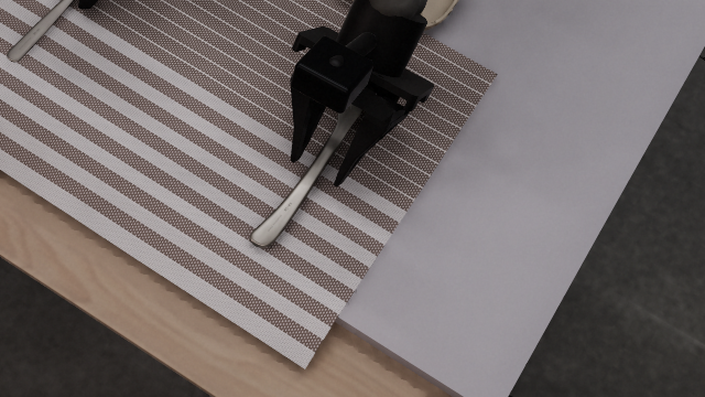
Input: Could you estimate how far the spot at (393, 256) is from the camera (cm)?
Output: 74.7
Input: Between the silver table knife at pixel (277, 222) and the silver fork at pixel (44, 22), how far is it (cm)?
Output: 27.1
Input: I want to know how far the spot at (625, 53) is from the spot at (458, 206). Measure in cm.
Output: 21.3
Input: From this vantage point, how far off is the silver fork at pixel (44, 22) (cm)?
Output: 79.9
